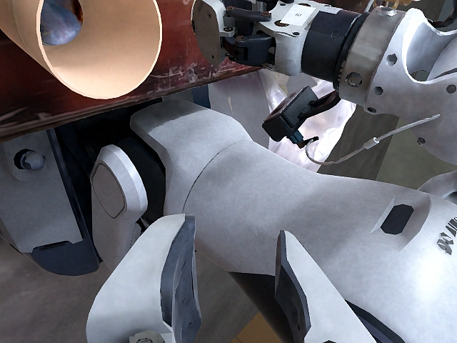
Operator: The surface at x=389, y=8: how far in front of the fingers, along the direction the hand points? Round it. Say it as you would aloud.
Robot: Eighteen centimetres
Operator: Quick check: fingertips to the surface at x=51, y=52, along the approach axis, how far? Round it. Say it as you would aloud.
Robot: Twenty-three centimetres
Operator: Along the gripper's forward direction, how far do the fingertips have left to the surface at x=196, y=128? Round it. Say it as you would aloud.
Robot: Thirty-seven centimetres
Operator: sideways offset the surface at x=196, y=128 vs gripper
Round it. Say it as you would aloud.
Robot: Six centimetres to the left
